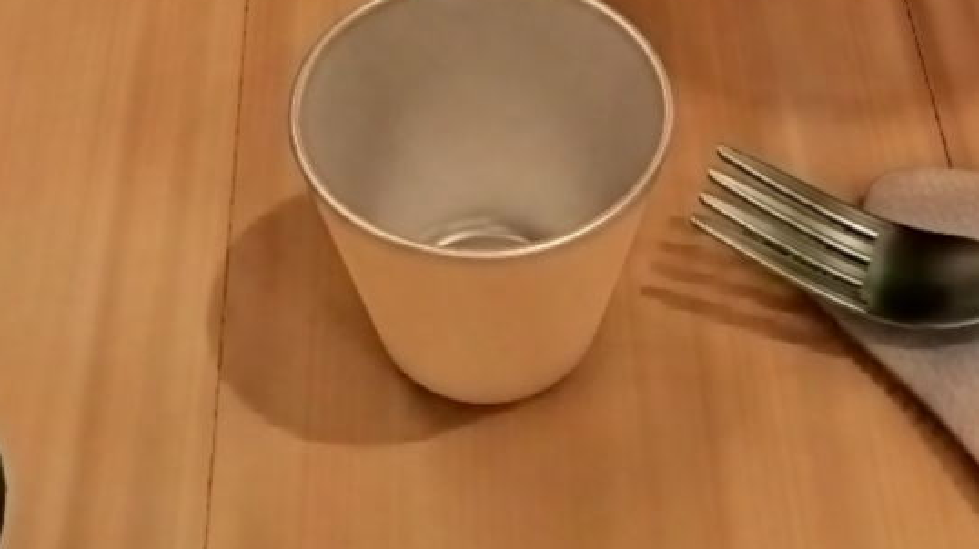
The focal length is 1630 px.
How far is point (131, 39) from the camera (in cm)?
38.1
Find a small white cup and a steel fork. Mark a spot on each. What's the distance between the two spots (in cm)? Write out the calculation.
Small white cup: pixel (454, 93), depth ≈ 31.9 cm
Steel fork: pixel (899, 279), depth ≈ 32.2 cm
Offset in the image plane ≈ 9.5 cm
Depth offset = 32.2 - 31.9 = 0.3 cm
Straight-line distance = sqrt(offset in the image plane^2 + depth offset^2) = sqrt(9.5^2 + 0.3^2) = 9.5 cm
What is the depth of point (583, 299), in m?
0.290
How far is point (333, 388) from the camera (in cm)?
32.1
